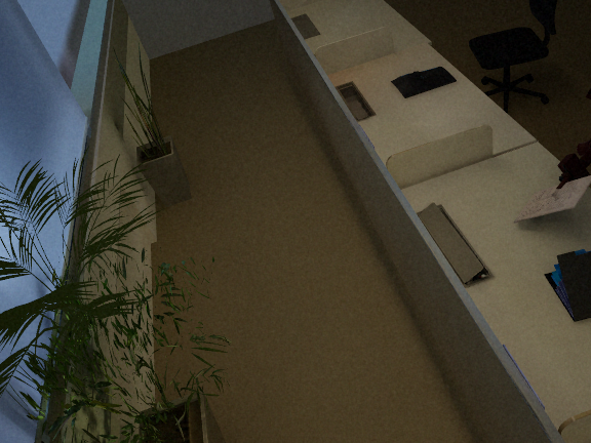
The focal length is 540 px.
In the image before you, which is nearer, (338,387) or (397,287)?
(338,387)

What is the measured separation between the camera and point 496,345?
1.603 metres

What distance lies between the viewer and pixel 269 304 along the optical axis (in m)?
3.309

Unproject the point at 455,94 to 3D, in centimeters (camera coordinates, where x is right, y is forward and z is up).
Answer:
(94.2, 313.7, 74.8)

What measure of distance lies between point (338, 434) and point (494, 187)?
139.6cm

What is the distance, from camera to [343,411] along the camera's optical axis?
266.9 centimetres

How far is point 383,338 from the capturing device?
291.7 cm

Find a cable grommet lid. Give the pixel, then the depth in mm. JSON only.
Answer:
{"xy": [449, 240], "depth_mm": 2276}

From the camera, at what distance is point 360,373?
2798mm

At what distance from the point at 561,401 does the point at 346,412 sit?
3.931 feet

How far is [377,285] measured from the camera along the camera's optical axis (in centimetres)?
320.0

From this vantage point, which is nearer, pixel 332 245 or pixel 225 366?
pixel 225 366

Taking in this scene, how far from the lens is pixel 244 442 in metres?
2.686

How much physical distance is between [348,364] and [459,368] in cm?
79.1

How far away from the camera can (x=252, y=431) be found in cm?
271.9

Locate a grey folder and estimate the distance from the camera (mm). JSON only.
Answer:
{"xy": [582, 278], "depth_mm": 1875}

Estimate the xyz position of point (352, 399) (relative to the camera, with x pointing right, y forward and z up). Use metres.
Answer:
(0.288, 2.704, -0.897)

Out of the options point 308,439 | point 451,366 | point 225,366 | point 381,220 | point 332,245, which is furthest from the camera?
point 332,245

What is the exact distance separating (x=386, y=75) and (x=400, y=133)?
69.7 centimetres
